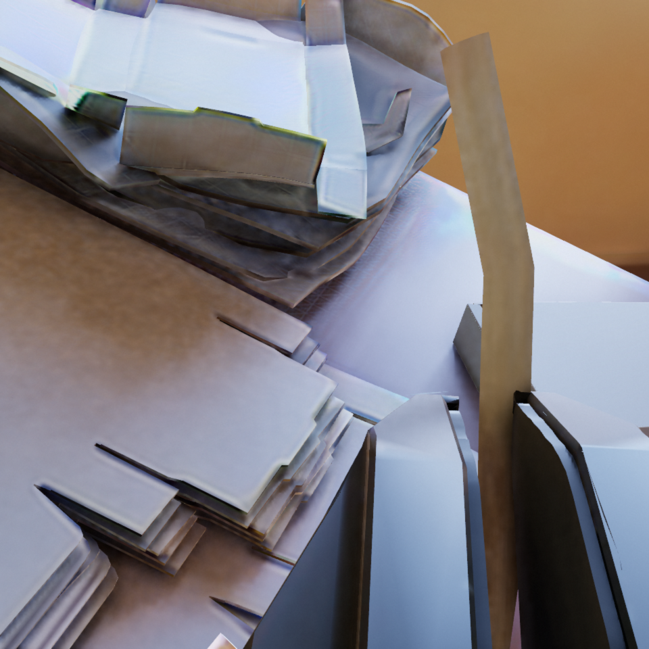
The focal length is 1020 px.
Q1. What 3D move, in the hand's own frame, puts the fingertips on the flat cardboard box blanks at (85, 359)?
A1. Shift 0.128 meters left, 0.121 meters down and 0.219 meters forward.

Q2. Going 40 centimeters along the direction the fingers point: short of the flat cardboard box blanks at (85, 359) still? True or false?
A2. false

